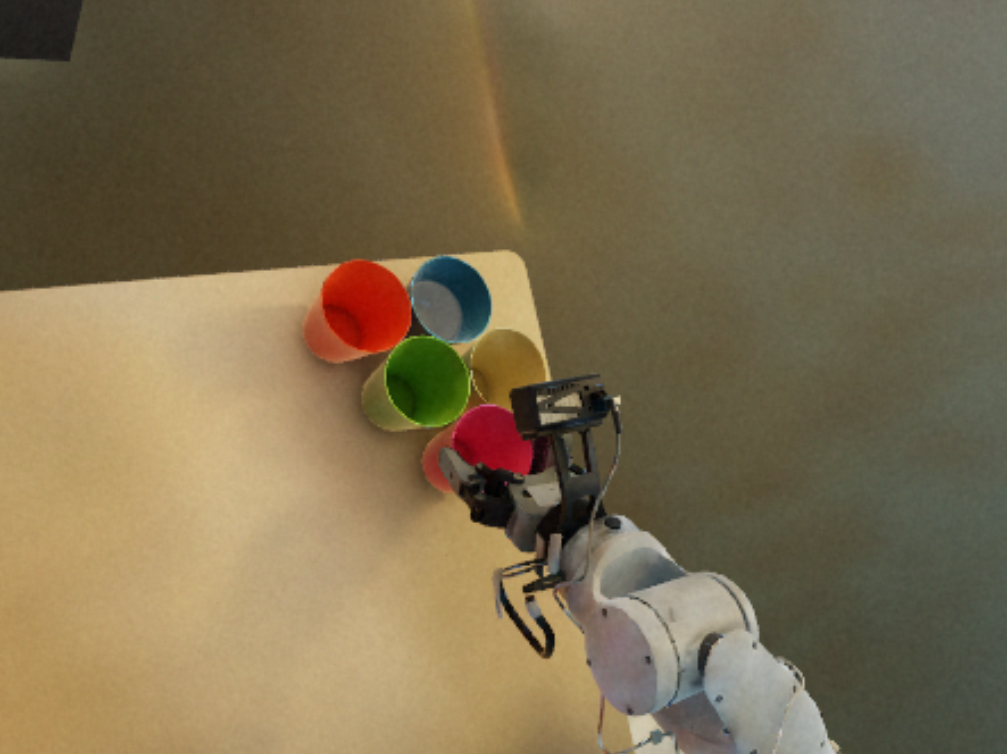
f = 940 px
**Question:** What's the 3D distance the green plastic cup near (412, 398) to the blue plastic cup near (437, 296)? Measure in millimeters. Digits only.
**Answer:** 96

**Question:** How wide does the hand have to open to take the green plastic cup near (412, 398)? Measure in millimeters. Digits only.
**Answer:** 91

**Question:** Jaw opening for the orange red plastic cup near (351, 294)? Measure in millimeters. Digits only.
**Answer:** 77

**Question:** Find the distance between the orange red plastic cup near (351, 294) and the camera. Measure in millimeters. Digits only.
**Answer:** 817

